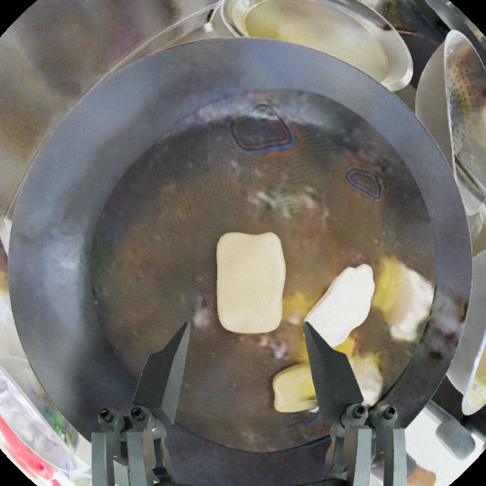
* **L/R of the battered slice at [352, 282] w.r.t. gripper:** right
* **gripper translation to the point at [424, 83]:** 0.236 metres to the right / 0.220 metres up / 0.135 metres forward
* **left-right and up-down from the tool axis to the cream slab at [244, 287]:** 0.001 metres to the left / 0.002 metres up
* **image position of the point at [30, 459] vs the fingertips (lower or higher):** lower
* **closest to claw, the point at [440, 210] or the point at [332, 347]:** the point at [332, 347]
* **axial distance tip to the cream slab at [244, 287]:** 0.034 metres
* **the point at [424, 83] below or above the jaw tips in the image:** above
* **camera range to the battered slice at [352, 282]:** 0.157 metres
